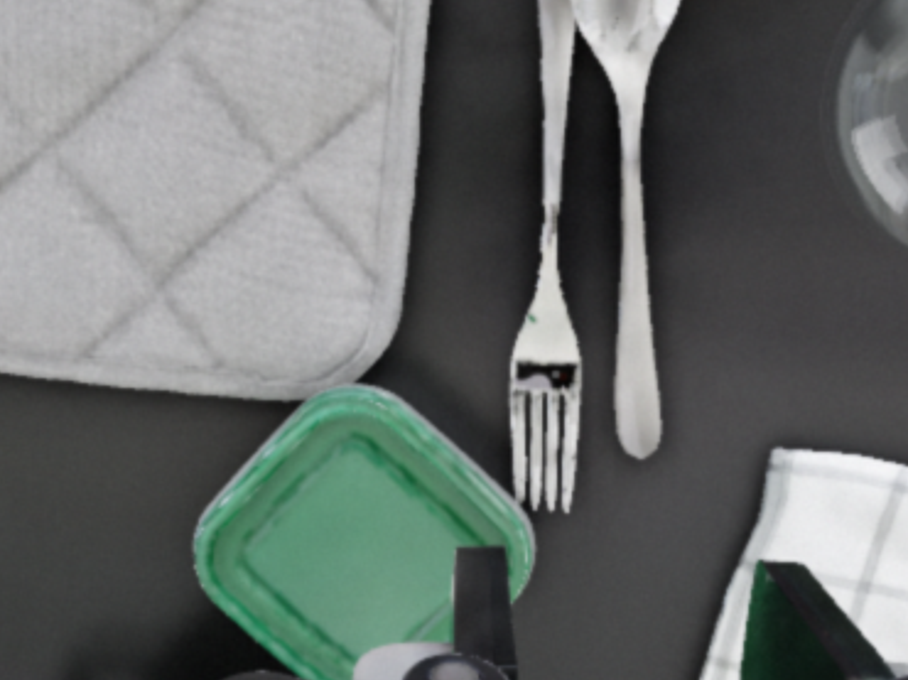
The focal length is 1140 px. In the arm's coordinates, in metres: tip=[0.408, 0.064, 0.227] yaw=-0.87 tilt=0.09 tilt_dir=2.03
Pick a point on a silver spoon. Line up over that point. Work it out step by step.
Silver spoon: pixel (612, 33)
Where the gripper would land: (578, 344)
Error right in the picture ≈ 0.002 m
Error up in the picture ≈ 0.094 m
Picture right, in the arm's axes = (cos(yaw), sin(yaw)) = (cos(-0.87), sin(-0.87)) = (0.645, -0.764)
Picture up, in the arm's axes = (-sin(yaw), cos(yaw)) = (0.764, 0.645)
Move = error right × picture right + error up × picture up = 0.002 × (0.645, -0.764) + 0.094 × (0.764, 0.645) = (0.073, 0.059) m
Target = tip + move = (0.408, 0.064) + (0.073, 0.059) = (0.481, 0.123) m
Distance to move = √(0.073² + 0.059²) = 0.094 m
Already lined up (within 0.02 m)? 0.094 ≥ 0.02, so no
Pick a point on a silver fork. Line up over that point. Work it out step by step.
Silver fork: pixel (553, 352)
Where the gripper would land: (578, 344)
Error right in the picture ≈ -0.008 m
Error up in the picture ≈ -0.002 m
Picture right, in the arm's axes = (cos(yaw), sin(yaw)) = (cos(-0.87), sin(-0.87)) = (0.645, -0.764)
Picture up, in the arm's axes = (-sin(yaw), cos(yaw)) = (0.764, 0.645)
Move = error right × picture right + error up × picture up = -0.008 × (0.645, -0.764) + (-0.002) × (0.764, 0.645) = (-0.007, 0.005) m
Target = tip + move = (0.408, 0.064) + (-0.007, 0.005) = (0.401, 0.069) m
Distance to move = √((-0.007)² + 0.005²) = 0.009 m
Already lined up (within 0.02 m)? 0.009 < 0.02, so yes
